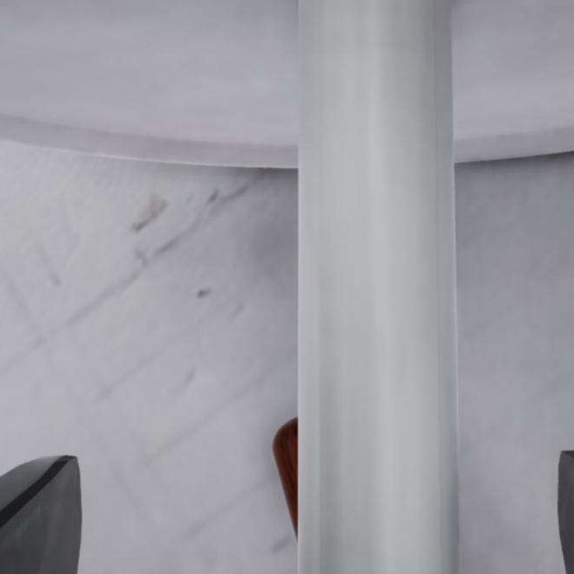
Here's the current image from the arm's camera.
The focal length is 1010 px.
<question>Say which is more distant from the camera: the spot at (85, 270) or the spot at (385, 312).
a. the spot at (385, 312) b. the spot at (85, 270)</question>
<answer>b.</answer>
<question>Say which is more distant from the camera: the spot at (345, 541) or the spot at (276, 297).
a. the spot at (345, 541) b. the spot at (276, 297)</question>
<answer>b.</answer>
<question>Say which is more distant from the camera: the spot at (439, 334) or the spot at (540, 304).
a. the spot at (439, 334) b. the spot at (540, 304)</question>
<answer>b.</answer>
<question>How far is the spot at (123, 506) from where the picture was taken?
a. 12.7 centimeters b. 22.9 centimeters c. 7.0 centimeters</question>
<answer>b.</answer>
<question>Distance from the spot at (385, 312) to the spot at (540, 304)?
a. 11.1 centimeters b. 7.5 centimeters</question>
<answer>a.</answer>
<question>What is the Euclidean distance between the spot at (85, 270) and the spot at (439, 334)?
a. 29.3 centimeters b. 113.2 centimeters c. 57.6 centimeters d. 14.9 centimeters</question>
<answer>d.</answer>
